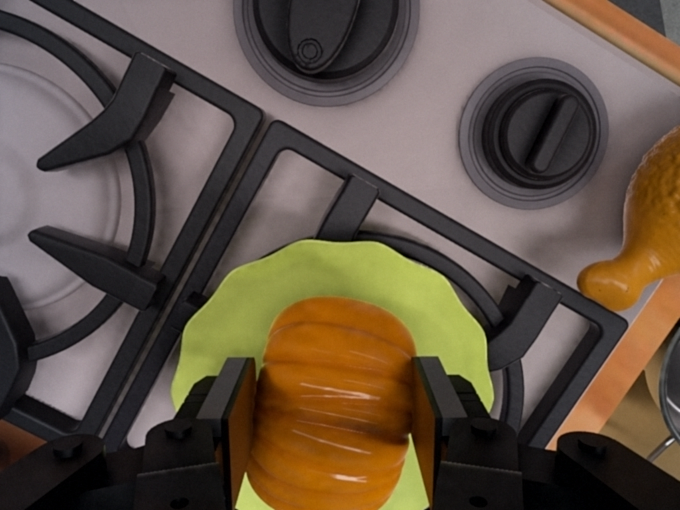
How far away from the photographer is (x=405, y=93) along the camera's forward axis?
8.09 inches

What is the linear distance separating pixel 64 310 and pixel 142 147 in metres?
0.07

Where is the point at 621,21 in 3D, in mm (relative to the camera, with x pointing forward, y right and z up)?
(213, 103, 85)

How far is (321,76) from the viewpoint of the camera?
0.627 ft

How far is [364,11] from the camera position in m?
0.19

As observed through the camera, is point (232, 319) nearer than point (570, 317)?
Yes

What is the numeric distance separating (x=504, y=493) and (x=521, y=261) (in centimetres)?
13.3

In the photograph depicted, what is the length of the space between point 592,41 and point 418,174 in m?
0.07

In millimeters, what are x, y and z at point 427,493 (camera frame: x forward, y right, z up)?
(126, 19, -51)

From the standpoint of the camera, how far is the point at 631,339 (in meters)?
0.24

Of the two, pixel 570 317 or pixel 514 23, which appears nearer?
pixel 514 23

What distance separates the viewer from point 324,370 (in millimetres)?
143

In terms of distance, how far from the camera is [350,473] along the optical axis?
14.3 cm

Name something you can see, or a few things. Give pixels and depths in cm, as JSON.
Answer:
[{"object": "knob", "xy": [553, 111], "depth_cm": 18.6}, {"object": "orange pumpkin", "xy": [340, 390], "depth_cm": 14.1}]

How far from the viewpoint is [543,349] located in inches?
8.80

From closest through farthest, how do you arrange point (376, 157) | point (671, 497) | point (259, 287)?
1. point (671, 497)
2. point (259, 287)
3. point (376, 157)

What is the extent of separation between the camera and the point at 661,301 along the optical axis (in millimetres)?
233

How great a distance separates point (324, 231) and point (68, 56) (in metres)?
0.10
